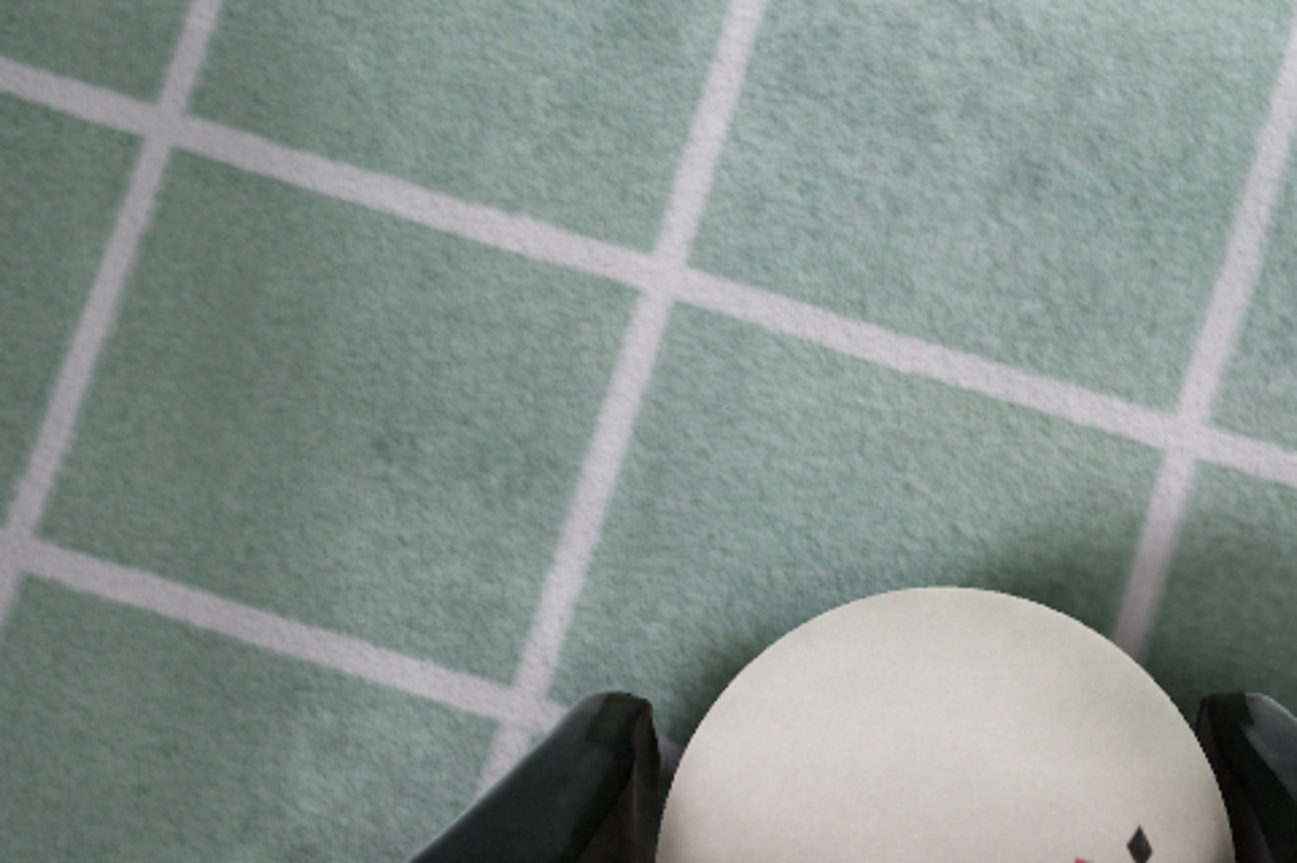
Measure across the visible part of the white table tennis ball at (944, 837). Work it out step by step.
Physical size ≈ 3.7 cm
Opposite edges: (658, 837), (1232, 837)
Apparent size = 1232 − 658 = 574 px
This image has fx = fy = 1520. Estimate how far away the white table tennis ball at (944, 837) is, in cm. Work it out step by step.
Depth = focal length × physical size / apparent size = 1520 × 3.7 / 574 = 9.8 cm
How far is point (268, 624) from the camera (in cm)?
13.3
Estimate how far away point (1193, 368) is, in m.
0.132
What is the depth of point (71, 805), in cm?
13.1
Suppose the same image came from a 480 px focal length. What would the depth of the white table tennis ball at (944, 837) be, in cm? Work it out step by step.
Depth = focal length × physical size / apparent size = 480 × 3.7 / 574 = 3.1 cm
